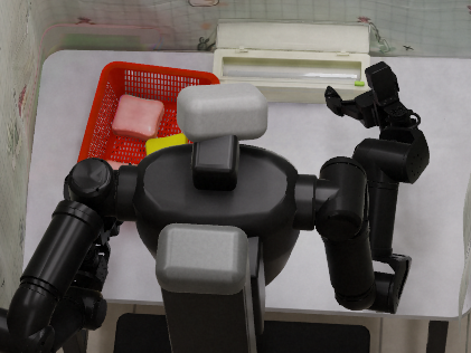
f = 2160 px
Measured across, the pink block seen at (131,121) comes to 0.1 metres.
Relative to the camera, the pink block seen at (131,121) sits at a depth of 4.6 metres.
